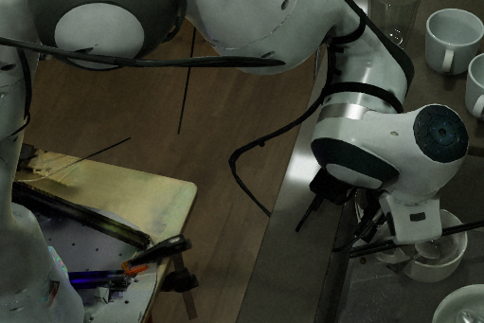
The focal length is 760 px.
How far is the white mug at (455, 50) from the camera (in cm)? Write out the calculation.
True size ≈ 10.5 cm
Opposite edges: (455, 8), (455, 74)
Size in the image = 74 - 8 = 66 px
Depth = focal length · true size / size in the image = 760 · 10.5 / 66 = 120.9 cm
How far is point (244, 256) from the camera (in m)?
2.099
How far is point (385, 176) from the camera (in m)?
0.890
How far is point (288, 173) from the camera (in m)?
1.088
